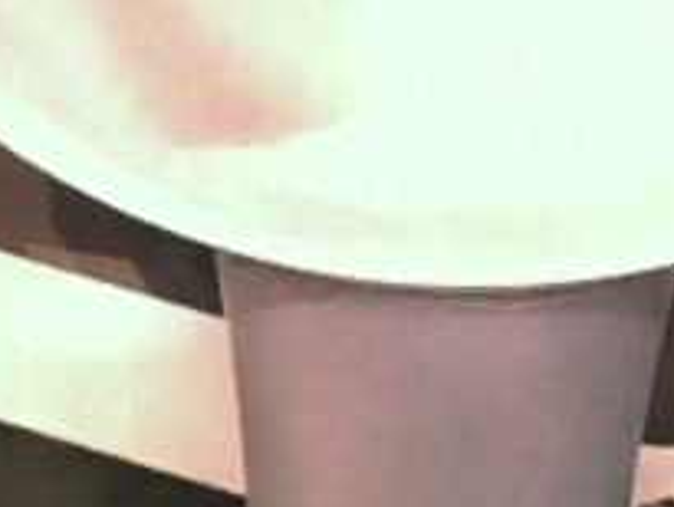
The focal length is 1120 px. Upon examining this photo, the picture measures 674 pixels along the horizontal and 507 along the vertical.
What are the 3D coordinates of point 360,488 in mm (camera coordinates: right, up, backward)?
(2, -16, -78)

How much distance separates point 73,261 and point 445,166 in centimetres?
5.1

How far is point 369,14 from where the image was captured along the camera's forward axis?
106 mm

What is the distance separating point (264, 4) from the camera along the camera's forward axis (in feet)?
0.350

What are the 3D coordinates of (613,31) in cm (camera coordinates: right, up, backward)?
(2.6, 2.1, -10.3)

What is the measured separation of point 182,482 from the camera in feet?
0.532

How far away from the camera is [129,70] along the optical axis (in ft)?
0.338

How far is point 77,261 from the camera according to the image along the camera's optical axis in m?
0.131

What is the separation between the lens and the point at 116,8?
106 millimetres

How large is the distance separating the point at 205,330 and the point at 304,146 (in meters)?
0.035

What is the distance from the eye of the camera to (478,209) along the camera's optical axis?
97mm

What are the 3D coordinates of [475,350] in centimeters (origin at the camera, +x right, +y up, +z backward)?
(1.0, -0.7, -7.8)

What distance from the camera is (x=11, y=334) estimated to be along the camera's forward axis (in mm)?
132

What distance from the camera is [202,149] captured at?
100 millimetres
